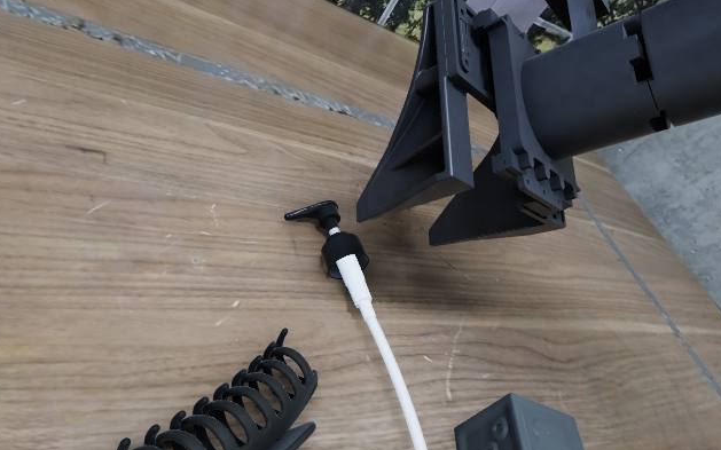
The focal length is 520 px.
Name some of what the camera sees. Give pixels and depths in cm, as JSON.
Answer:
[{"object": "black pump nozzle", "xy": [346, 252], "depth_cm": 35.2}, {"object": "black hair clip", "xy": [279, 434], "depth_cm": 24.4}]

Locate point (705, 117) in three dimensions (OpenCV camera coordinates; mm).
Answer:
(155, -48, 235)

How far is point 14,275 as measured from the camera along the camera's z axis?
24.9 centimetres

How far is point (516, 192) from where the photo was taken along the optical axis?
28.4 centimetres

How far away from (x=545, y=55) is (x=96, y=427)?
0.896 ft

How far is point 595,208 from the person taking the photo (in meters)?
0.789

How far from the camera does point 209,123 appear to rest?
40.7 centimetres

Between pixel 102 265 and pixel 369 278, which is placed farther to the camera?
pixel 369 278

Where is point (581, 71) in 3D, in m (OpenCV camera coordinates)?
(0.103, -0.071, 0.243)

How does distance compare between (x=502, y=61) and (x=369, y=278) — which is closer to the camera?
(x=502, y=61)

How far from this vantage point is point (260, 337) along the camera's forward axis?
0.304 metres

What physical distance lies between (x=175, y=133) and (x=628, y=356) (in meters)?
0.487

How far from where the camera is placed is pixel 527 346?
0.451 metres

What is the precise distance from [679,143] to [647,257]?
0.257 m

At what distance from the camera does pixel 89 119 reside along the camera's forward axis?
341 millimetres

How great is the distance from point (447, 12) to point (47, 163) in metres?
0.238

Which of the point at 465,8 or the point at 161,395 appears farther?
the point at 465,8

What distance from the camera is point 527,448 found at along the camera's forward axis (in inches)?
11.26
